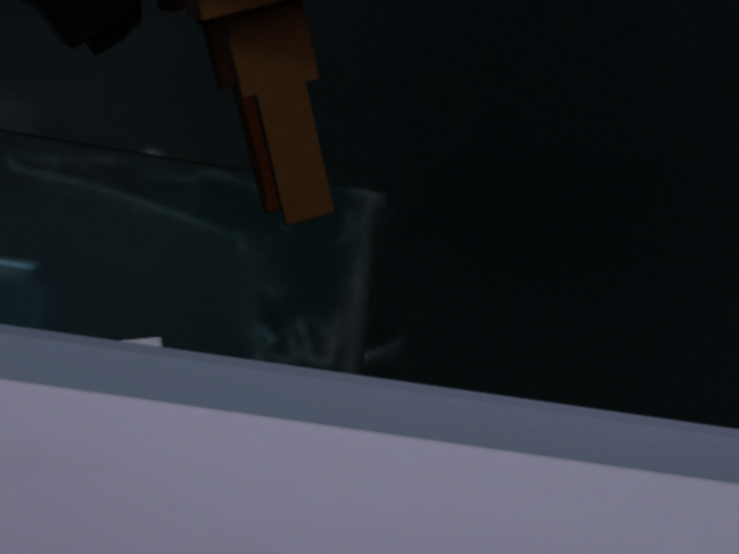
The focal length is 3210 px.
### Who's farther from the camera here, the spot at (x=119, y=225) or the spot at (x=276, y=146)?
The spot at (x=119, y=225).

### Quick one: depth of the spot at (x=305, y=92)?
83.3cm.

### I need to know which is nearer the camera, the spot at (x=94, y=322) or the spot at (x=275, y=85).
The spot at (x=275, y=85).

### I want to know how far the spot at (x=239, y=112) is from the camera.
86.9cm.

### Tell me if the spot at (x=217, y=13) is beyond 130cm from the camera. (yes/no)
No.

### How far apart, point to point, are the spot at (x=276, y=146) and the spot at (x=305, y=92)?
1.6cm.

